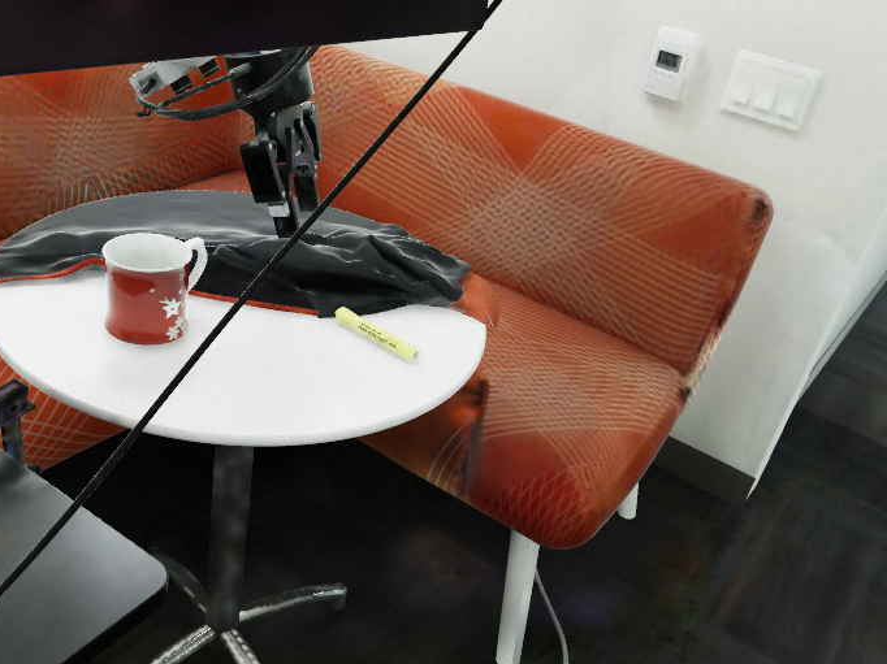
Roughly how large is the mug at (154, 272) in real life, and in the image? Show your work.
Actual span: about 12.7 cm
Edge pixels: (154, 233), (154, 345)
Span in pixels = 345 - 233 = 112 px
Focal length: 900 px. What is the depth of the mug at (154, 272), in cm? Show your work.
Depth = focal length * actual span / span in pixels = 900 * 12.7 / 112 = 102.1 cm
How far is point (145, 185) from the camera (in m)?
1.914
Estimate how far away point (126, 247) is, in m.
0.983
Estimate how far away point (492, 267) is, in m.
1.818
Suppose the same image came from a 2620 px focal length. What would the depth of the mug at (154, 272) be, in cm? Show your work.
Depth = focal length * actual span / span in pixels = 2620 * 12.7 / 112 = 297.1 cm
